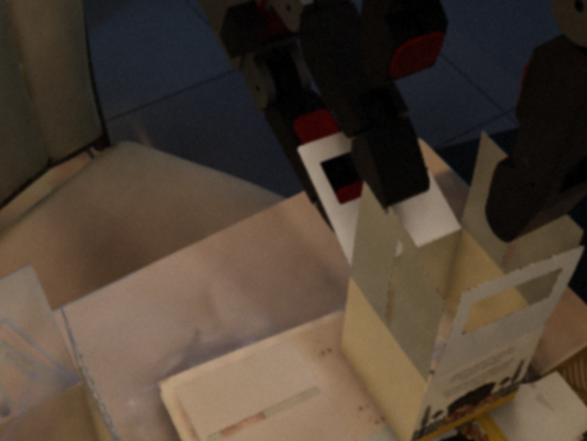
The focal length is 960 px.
[request] So how far away from us is the spot at (416, 430) in this picture? Roughly is fine. Answer in a sentence.
[reply] I'd estimate 69 centimeters.
[request] Is the spot at (48, 109) or is the white box @ (413, 293) the farther one from the camera? Answer in a sentence.
[reply] I think the spot at (48, 109).
[request] What's the as-the-crow-flies distance from the spot at (27, 150) to the white box @ (413, 293)? Roughly is fine. Answer in a sentence.
[reply] The distance is about 74 centimeters.
[request] I'm checking: the spot at (379, 304) further than 86 centimeters from the camera?
[reply] no
